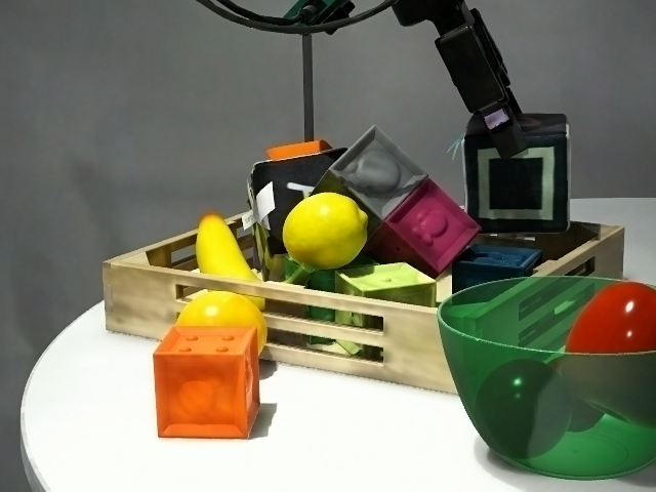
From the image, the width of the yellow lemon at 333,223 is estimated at 58 millimetres.
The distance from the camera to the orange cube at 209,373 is 767 millimetres.
